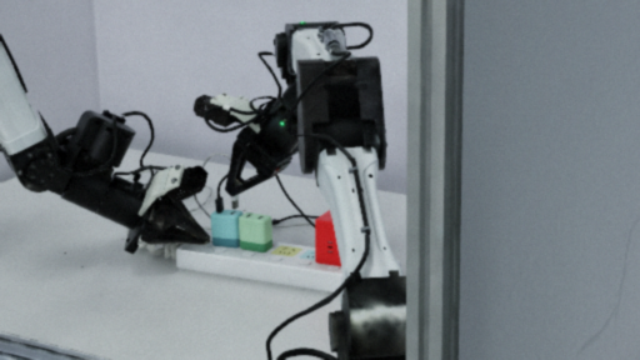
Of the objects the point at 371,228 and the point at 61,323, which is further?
the point at 61,323

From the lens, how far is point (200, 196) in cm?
230.9

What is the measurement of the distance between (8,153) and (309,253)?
413 mm

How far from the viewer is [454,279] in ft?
3.57

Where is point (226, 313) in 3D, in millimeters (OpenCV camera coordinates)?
(-116, 166, 1866)

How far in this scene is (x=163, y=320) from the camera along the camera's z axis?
72.71 inches

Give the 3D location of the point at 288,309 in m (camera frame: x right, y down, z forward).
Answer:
(-0.040, 0.162, 1.875)

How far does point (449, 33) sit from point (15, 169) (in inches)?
39.17

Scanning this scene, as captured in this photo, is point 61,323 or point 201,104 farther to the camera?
point 201,104

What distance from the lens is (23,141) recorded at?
1883mm

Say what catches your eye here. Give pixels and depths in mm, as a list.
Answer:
- green plug [261,235]: 1977 mm
- blue plug [221,228]: 2001 mm

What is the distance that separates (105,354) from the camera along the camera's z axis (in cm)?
175.3

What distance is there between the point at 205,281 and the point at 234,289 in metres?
0.05

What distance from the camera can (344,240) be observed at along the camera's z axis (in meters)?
1.52

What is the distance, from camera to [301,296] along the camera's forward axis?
1.91 meters

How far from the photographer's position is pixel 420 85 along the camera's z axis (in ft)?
3.40

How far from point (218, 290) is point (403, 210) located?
402 millimetres

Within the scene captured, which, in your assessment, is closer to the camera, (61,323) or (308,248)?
(61,323)
